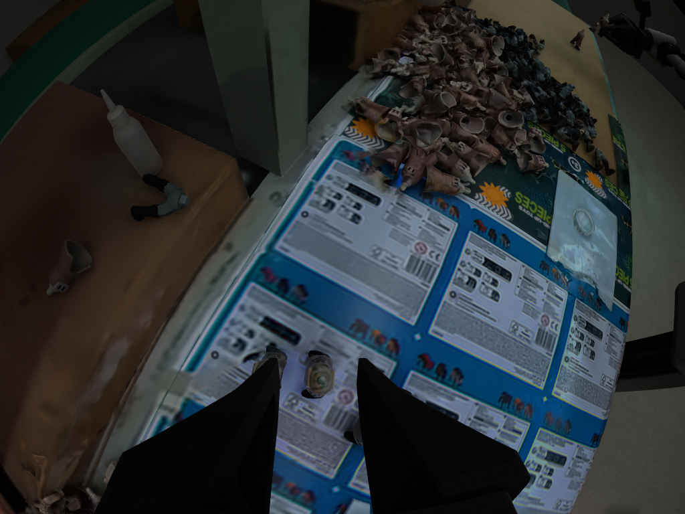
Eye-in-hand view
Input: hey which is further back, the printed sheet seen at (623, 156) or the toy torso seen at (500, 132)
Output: the printed sheet
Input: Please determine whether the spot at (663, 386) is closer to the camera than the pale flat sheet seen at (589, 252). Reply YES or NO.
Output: NO
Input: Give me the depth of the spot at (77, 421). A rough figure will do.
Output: roughly 6 inches
